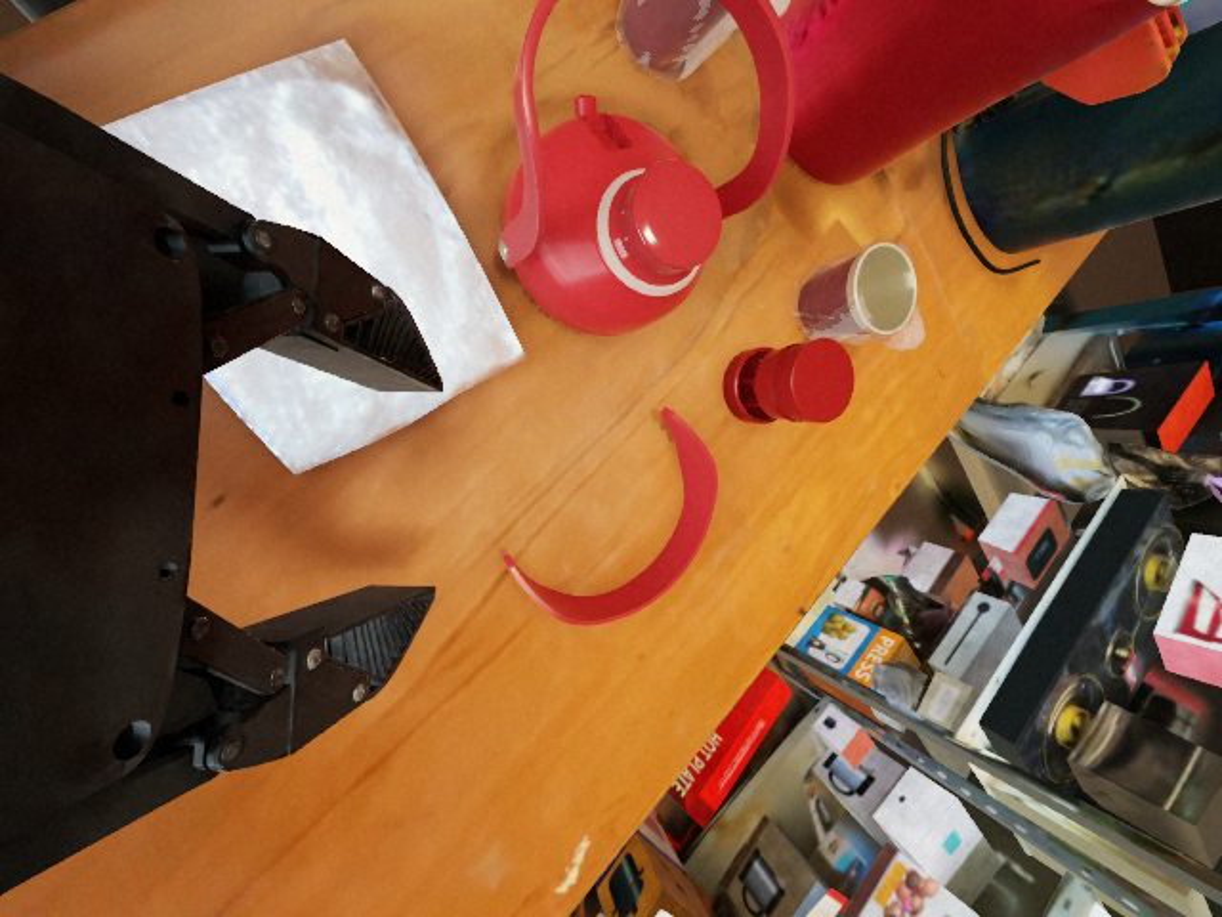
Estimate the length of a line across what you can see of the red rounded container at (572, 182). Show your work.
True size ≈ 11.0 cm
Edge pixels: (498, 241), (645, 125)
Apparent size = sqrt((645 - 498)^2 + (241 - 125)^2) = 187 px
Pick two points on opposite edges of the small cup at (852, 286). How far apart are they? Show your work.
True size ≈ 6.7 cm
Edge pixels: (848, 252), (861, 343)
Apparent size = sqrt((861 - 848)^2 + (343 - 252)^2) = 92 px
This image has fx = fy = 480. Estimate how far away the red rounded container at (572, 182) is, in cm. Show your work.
Distance from the camera = focal length * true size / apparent size = 480 * 11.0 / 187 = 28.2 cm
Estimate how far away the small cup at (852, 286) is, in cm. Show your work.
Distance from the camera = focal length * true size / apparent size = 480 * 6.7 / 92 = 35.0 cm
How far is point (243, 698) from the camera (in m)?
0.102
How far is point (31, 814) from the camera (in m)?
0.053
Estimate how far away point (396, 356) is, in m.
0.152
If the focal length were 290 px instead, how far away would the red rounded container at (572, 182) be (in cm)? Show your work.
Distance from the camera = focal length * true size / apparent size = 290 * 11.0 / 187 = 17.1 cm
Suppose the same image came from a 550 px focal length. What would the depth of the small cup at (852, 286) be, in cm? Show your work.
Distance from the camera = focal length * true size / apparent size = 550 * 6.7 / 92 = 40.1 cm
